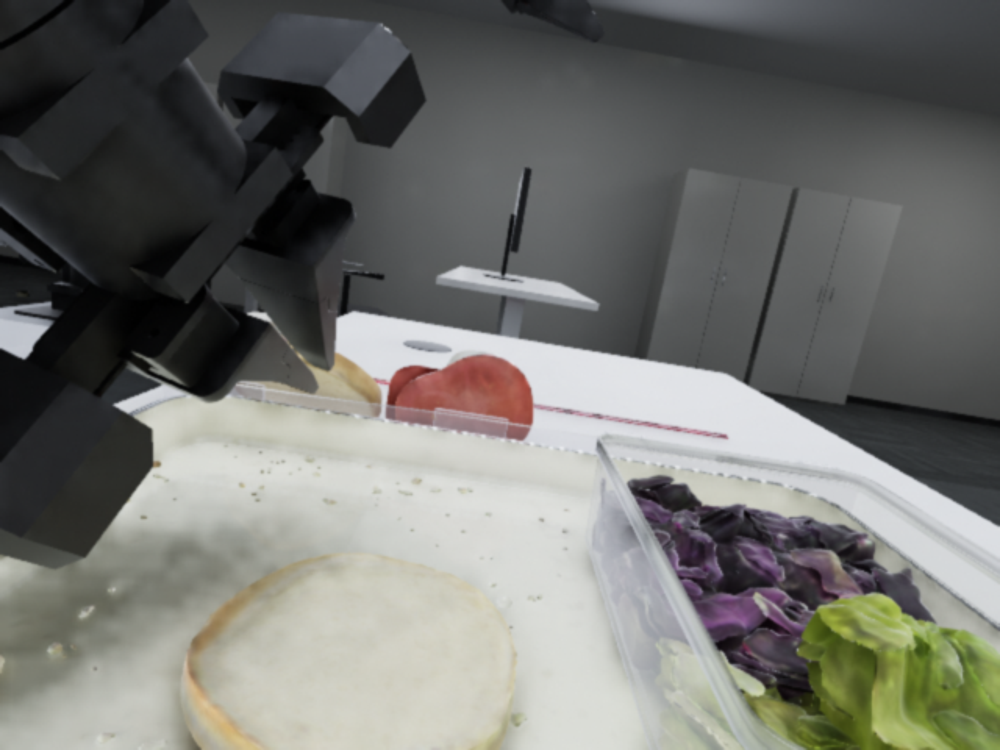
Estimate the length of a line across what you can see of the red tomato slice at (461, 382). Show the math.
Real size: about 6.9 cm
Endpoints: (417, 376), (532, 393)
Size in pixels = sqrt((532 - 417)^2 + (393 - 376)^2) = 116 px
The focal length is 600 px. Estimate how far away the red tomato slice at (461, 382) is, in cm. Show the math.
Distance from the camera = focal length * real size / size in pixels = 600 * 6.9 / 116 = 35.7 cm
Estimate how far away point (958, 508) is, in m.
0.45
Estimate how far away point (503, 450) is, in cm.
34.1
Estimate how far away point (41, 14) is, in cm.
10.9
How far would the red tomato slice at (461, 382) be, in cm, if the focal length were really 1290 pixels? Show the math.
Distance from the camera = focal length * real size / size in pixels = 1290 * 6.9 / 116 = 76.7 cm
